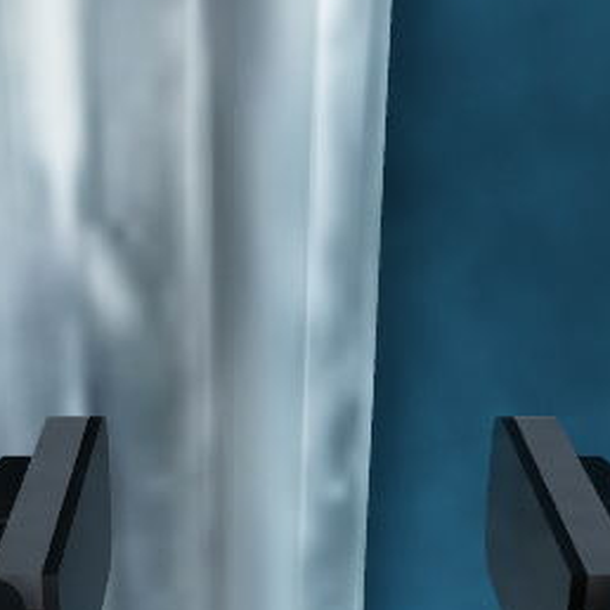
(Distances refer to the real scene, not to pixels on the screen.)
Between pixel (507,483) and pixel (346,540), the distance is three centimetres.
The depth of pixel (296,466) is seventeen centimetres.
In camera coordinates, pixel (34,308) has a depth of seventeen centimetres.
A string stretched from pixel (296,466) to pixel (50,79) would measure six centimetres.
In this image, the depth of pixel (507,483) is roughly fifteen centimetres.
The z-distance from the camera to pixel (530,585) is fourteen centimetres.
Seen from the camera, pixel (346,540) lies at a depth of seventeen centimetres.
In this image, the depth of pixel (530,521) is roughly fourteen centimetres.
